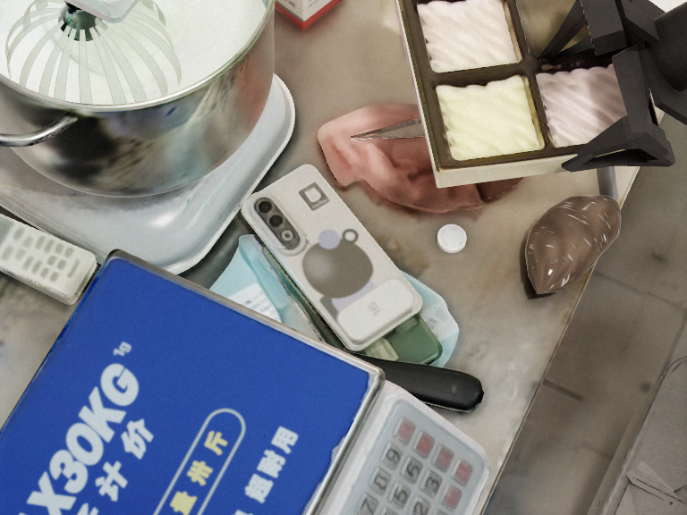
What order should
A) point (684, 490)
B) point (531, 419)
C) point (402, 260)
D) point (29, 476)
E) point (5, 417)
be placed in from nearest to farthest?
point (29, 476) < point (5, 417) < point (402, 260) < point (684, 490) < point (531, 419)

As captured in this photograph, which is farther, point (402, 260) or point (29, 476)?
point (402, 260)

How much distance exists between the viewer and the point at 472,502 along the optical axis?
1082 millimetres

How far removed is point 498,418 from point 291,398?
207 mm

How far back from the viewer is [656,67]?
1043mm

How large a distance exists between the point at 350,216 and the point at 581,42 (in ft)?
0.78

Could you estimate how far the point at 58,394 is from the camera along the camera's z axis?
1.03 m

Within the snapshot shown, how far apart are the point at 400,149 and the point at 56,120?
0.35 m

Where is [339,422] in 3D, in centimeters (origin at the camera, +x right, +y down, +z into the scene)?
(-0.3, 11.7, 102.5)

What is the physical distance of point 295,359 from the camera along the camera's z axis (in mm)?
1045

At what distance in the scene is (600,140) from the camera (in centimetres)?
106.1

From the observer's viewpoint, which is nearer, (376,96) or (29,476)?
(29,476)

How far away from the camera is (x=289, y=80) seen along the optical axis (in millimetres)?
1283

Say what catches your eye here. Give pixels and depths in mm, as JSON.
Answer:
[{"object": "whisk attachment", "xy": [69, 14], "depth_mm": 1029}, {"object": "white phone", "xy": [334, 278], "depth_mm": 1179}, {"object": "small white cap", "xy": [448, 235], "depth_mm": 1218}, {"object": "remote control", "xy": [24, 246], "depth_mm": 1181}, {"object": "brown piping bag", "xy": [565, 253], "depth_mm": 1180}]

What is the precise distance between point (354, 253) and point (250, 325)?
0.536 feet

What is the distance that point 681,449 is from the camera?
1.72 m

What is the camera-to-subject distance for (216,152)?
3.569 ft

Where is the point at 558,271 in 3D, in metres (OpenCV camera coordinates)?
(0.175, 0.011, 1.177)
